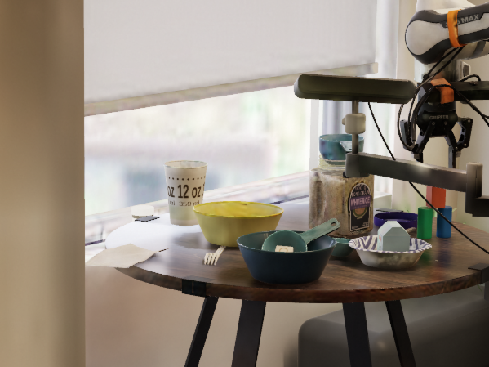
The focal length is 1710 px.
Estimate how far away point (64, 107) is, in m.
1.462
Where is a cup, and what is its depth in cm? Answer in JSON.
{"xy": [187, 172], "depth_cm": 341.7}
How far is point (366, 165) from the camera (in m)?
2.463
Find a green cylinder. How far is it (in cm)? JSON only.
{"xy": [422, 230], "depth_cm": 333.7}
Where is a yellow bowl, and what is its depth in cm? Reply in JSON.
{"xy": [215, 221], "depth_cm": 322.6}
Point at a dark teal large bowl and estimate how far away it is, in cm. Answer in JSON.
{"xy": [282, 270], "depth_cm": 293.9}
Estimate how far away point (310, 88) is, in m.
2.459
